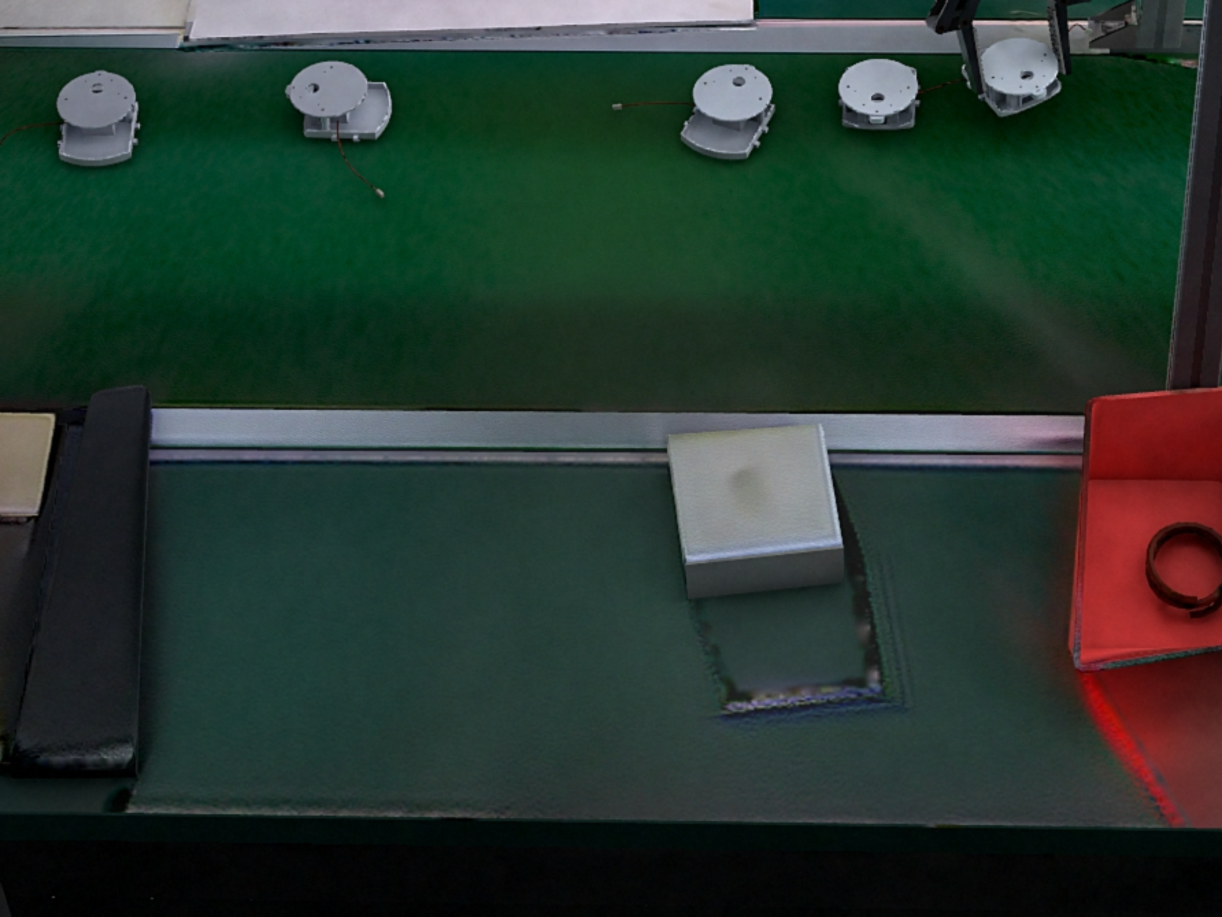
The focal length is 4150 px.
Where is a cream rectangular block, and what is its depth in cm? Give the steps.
Position in the image: (732, 529)
Edge pixels: (676, 517), (835, 500)
Size in the image = √((835 - 676)² + (517 - 500)²) = 160 px
Actual size ≈ 12.1 cm
Depth = focal length × actual size / size in the image = 4150 × 12.1 / 160 = 313.8 cm
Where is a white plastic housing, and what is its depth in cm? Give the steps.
Position in the image: (1022, 65)
Edge pixels: (1019, 38), (1019, 112)
Size in the image = 112 - 38 = 74 px
Actual size ≈ 6.3 cm
Depth = focal length × actual size / size in the image = 4150 × 6.3 / 74 = 353.3 cm
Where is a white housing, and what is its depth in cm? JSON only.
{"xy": [88, 102], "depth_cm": 347.9}
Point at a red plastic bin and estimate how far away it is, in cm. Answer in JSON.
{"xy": [1159, 590], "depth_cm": 310.0}
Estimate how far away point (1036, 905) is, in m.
3.84
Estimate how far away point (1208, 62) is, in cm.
289.2
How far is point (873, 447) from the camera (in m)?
3.23
